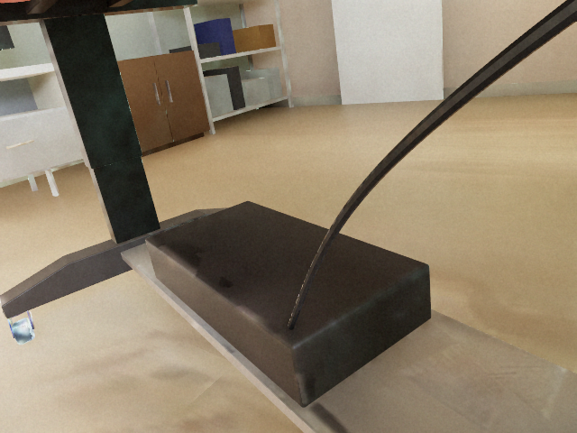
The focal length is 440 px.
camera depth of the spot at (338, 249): 27 inches.
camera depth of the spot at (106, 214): 41 inches.
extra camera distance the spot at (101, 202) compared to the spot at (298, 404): 20 inches.
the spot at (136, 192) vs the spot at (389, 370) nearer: The spot at (389, 370).
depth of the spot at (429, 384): 21 inches.
